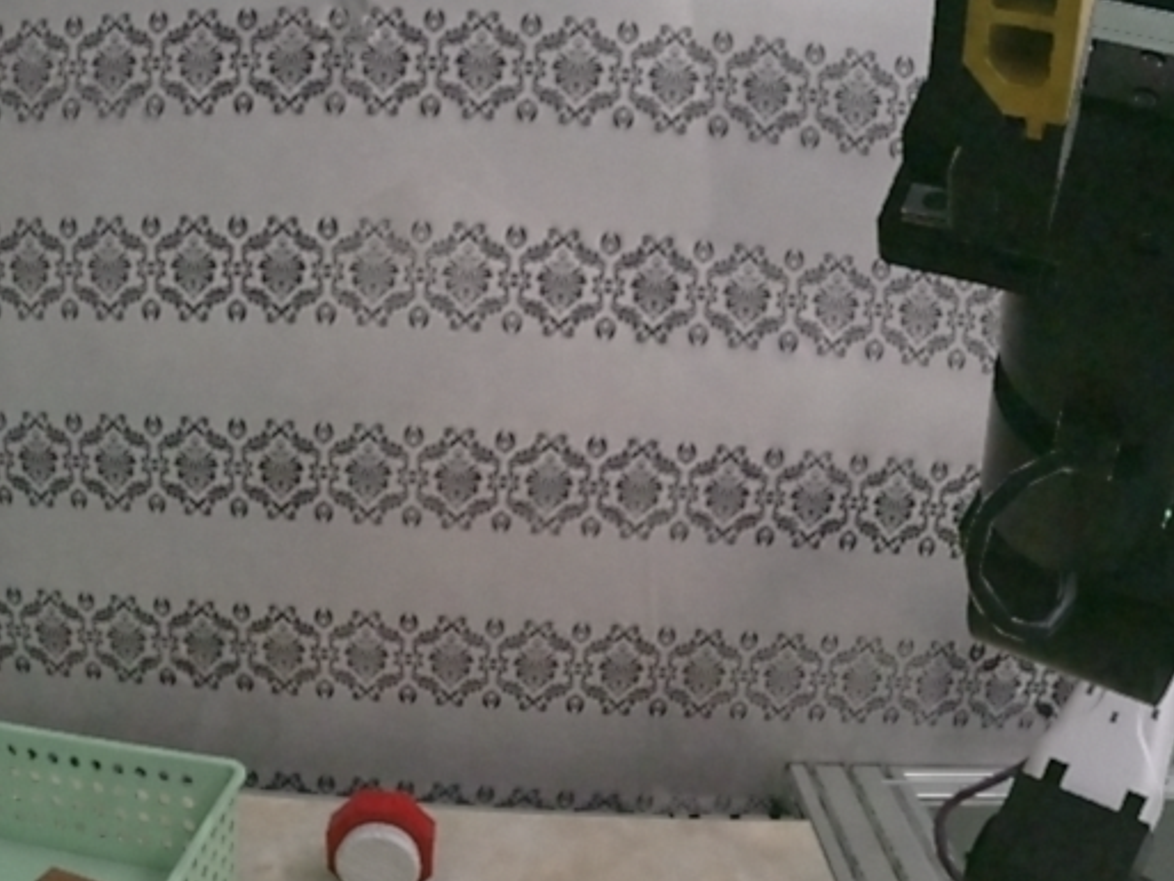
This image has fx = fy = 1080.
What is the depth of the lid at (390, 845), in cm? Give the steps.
Real size ≈ 6.2 cm
Endpoints: (325, 841), (434, 848)
Size in pixels = √((434 - 325)² + (848 - 841)²) = 109 px
Distance from the camera = focal length · real size / size in pixels = 1080 · 6.2 / 109 = 61.4 cm
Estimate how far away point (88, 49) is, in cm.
60.2
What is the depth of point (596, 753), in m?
0.778
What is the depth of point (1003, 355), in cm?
23.9
